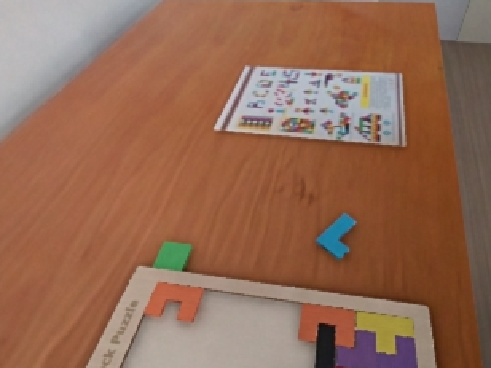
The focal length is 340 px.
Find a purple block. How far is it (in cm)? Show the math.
Position in the image: (404, 349)
Opposite edges: (376, 357), (415, 357)
Apparent span = 415 − 376 = 39 px
True span ≈ 2.9 cm
Distance from the camera = focal length × true span / apparent span = 340 × 2.9 / 39 = 25.3 cm
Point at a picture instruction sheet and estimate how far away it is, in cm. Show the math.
Position in the image: (341, 96)
Opposite edges: (231, 95), (403, 110)
Apparent span = √((403 − 231)² + (110 − 95)²) = 173 px
True span ≈ 24.9 cm
Distance from the camera = focal length × true span / apparent span = 340 × 24.9 / 173 = 48.9 cm
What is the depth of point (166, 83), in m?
0.551
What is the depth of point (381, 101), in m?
0.480
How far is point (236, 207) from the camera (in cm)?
37.3
